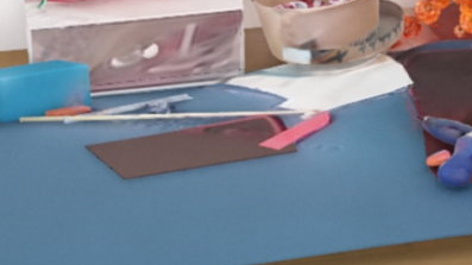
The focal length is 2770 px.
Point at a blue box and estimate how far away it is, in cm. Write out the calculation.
Position in the image: (49, 89)
Edges: (39, 61), (47, 111)
Size in pixels = √((47 - 39)² + (111 - 61)²) = 51 px
True size ≈ 5.9 cm
Depth = focal length · true size / size in pixels = 2770 · 5.9 / 51 = 320.5 cm
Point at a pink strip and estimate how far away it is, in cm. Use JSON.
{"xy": [274, 143], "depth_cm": 313.6}
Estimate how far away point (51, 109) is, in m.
3.229
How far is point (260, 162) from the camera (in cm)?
310.8
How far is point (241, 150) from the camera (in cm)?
312.8
